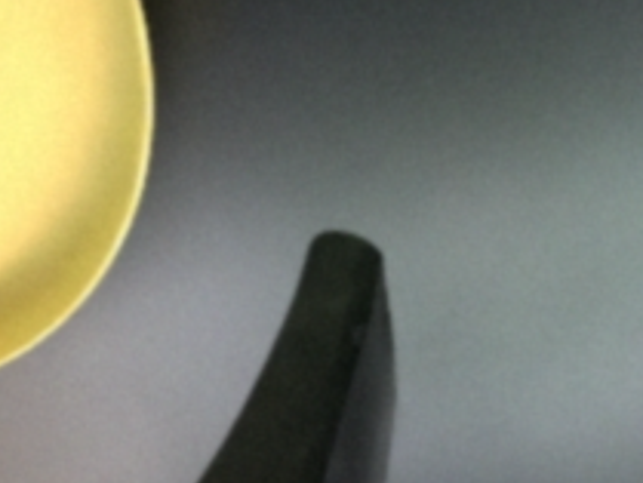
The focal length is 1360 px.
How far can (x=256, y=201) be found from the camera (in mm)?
308

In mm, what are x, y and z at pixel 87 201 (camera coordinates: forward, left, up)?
(308, 51, 9)

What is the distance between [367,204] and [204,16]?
55 millimetres

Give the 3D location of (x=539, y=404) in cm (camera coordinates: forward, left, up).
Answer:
(32.5, -5.3, -3.9)

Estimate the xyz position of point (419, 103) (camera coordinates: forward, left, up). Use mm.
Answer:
(287, -21, 29)

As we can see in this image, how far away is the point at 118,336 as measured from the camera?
0.335 m

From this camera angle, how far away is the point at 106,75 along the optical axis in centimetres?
29.2

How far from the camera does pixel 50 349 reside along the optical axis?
34.0 cm

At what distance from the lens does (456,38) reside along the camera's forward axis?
27.8cm

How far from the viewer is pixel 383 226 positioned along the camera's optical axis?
1.002ft

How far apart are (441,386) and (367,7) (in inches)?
3.88

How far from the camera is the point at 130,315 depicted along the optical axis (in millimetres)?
331

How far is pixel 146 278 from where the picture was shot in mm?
324

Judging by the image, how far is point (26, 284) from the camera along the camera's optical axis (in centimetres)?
32.2
